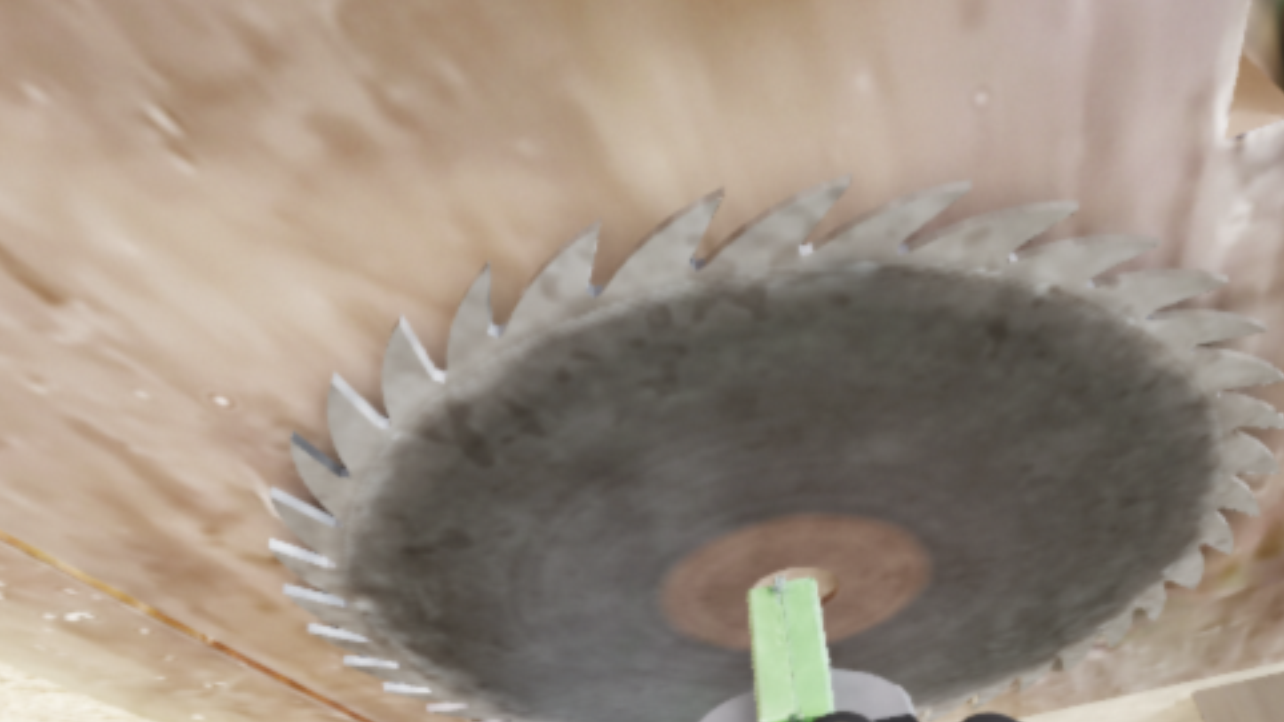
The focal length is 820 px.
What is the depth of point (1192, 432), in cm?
20.7
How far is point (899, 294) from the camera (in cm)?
16.0
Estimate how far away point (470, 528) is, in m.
0.20
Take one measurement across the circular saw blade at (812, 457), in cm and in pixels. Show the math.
True size: about 23.4 cm
Edge pixels: (288, 527), (1254, 398)
Size in pixels = sqrt((1254 - 288)^2 + (527 - 398)^2) = 975 px
